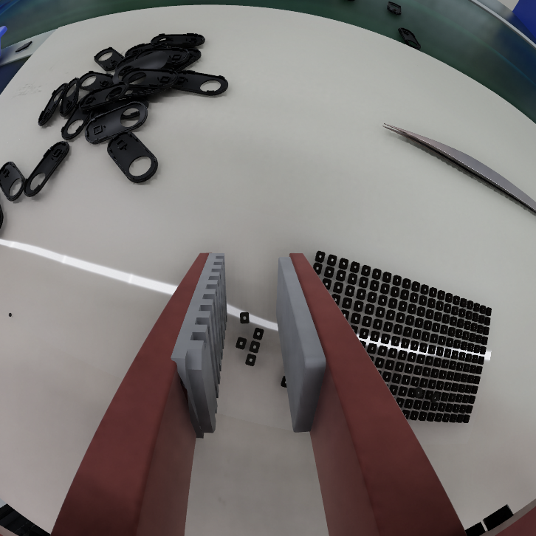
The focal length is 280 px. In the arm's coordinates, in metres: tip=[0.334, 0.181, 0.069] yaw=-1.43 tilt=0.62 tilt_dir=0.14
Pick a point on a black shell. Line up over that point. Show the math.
Black shell: at (109, 126)
Going straight down, the gripper lands at: (251, 293)
Offset right in the picture ≈ -0.067 m
Offset up in the picture ≈ 0.075 m
Picture right, in the arm's axes = (cos(yaw), sin(yaw)) = (cos(-1.43), sin(-1.43)) = (0.140, -0.990)
Picture up, in the arm's axes = (-sin(yaw), cos(yaw)) = (0.990, 0.140)
Move = offset right × picture right + offset up × picture up = -0.067 × (0.140, -0.990) + 0.075 × (0.990, 0.140) = (0.065, 0.077) m
Target = tip + move = (0.334, 0.181) + (0.065, 0.077) = (0.399, 0.258) m
Length of the move = √(0.065² + 0.077²) = 0.101 m
Lined up before moving (within 0.02 m)? 0.101 ≥ 0.02, so no
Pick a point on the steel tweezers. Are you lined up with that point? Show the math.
Steel tweezers: at (493, 176)
Going straight down, the gripper lands at: (251, 293)
Offset right in the picture ≈ 0.128 m
Offset up in the picture ≈ 0.060 m
Picture right, in the arm's axes = (cos(yaw), sin(yaw)) = (cos(-1.43), sin(-1.43)) = (0.140, -0.990)
Picture up, in the arm's axes = (-sin(yaw), cos(yaw)) = (0.990, 0.140)
Move = offset right × picture right + offset up × picture up = 0.128 × (0.140, -0.990) + 0.060 × (0.990, 0.140) = (0.077, -0.118) m
Target = tip + move = (0.334, 0.181) + (0.077, -0.118) = (0.411, 0.063) m
Length of the move = √(0.077² + (-0.118)²) = 0.141 m
Lined up (within 0.02 m)? 0.141 ≥ 0.02, so no
